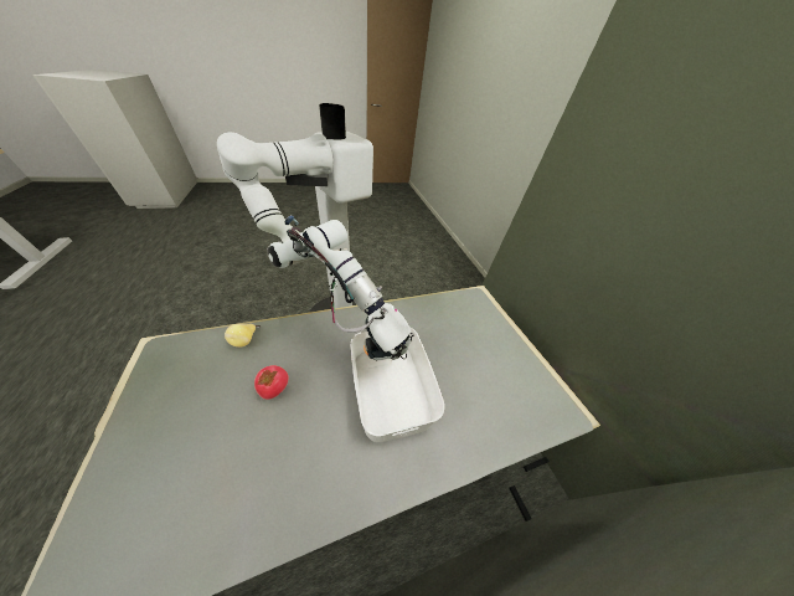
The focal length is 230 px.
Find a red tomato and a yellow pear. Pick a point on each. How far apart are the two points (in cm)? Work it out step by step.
Red tomato: at (267, 379), depth ≈ 59.4 cm
Yellow pear: at (236, 337), depth ≈ 67.7 cm
Gap across the image ≈ 16.4 cm
Depth gap = 67.7 - 59.4 = 8.3 cm
Distance = √(gap across the image² + depth gap²) = √(16.4² + 8.3²) = 18.4 cm
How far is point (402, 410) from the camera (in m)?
0.632
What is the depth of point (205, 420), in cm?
57.2
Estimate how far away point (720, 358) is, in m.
0.643
